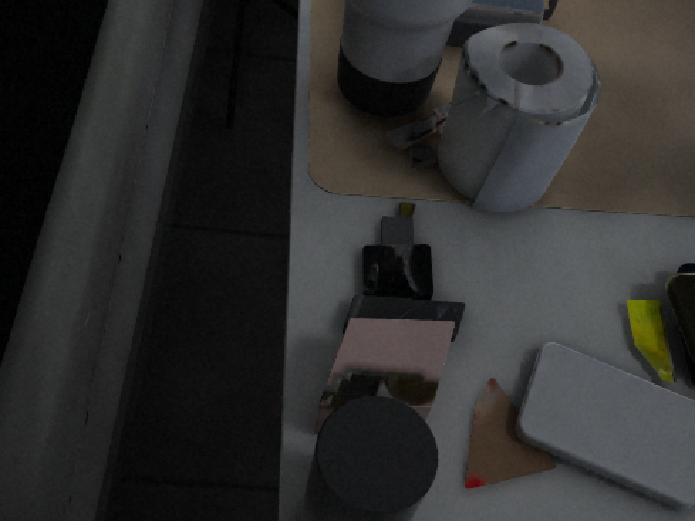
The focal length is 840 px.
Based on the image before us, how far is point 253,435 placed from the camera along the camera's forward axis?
4.177 ft

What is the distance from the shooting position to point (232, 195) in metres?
1.52

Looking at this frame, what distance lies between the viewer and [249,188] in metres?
1.54

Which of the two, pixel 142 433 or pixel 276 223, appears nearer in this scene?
pixel 142 433

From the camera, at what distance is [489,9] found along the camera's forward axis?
66.9 centimetres

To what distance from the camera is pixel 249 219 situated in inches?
58.95

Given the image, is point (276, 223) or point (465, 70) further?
point (276, 223)

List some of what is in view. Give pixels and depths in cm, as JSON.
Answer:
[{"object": "dark grey canister", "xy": [370, 491], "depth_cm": 38.0}, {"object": "brown paper packet", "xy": [491, 432], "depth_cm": 51.1}, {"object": "light grey rectangular slab", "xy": [613, 408], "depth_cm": 51.8}, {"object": "yellow note", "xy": [645, 338], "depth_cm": 55.7}, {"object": "white paper roll", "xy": [496, 129], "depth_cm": 54.7}]

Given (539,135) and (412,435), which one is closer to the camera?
(412,435)

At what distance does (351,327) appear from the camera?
1.624 ft

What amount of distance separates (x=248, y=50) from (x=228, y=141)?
0.832ft

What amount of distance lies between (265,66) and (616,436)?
1.35 m

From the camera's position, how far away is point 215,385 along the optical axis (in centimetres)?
131.2

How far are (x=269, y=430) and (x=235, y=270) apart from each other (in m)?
0.29

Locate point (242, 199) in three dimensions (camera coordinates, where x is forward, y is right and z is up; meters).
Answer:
(1.520, -0.189, 0.110)

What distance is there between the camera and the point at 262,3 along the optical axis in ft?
5.99

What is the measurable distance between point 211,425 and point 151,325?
197 millimetres

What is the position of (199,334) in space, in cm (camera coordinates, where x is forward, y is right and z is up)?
(135.8, -23.7, -11.8)
